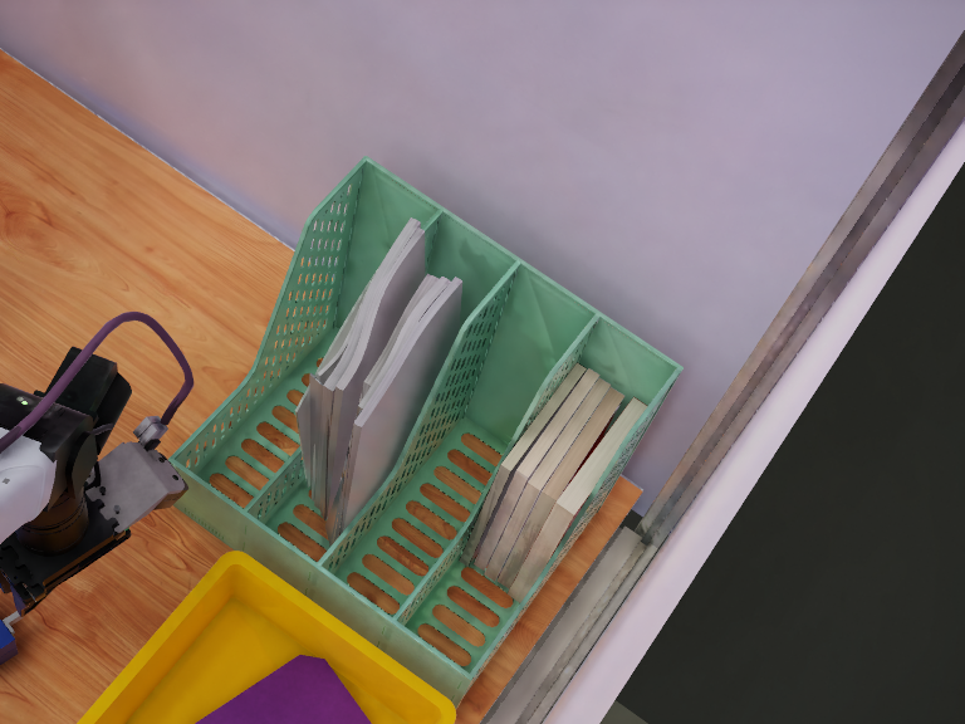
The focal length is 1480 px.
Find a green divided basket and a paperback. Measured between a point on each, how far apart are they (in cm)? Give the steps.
Green divided basket: pixel (518, 332), depth ~ 132.6 cm
Paperback: pixel (530, 494), depth ~ 124.4 cm
Difference in the image plane ~ 13.8 cm
Depth difference = 132.6 - 124.4 = 8.2 cm
Straight-line distance = sqrt(difference in the image plane**2 + depth difference**2) = sqrt(13.8**2 + 8.2**2) = 16.1 cm
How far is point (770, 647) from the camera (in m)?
2.26
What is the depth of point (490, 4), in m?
1.15
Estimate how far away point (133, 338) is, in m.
1.46
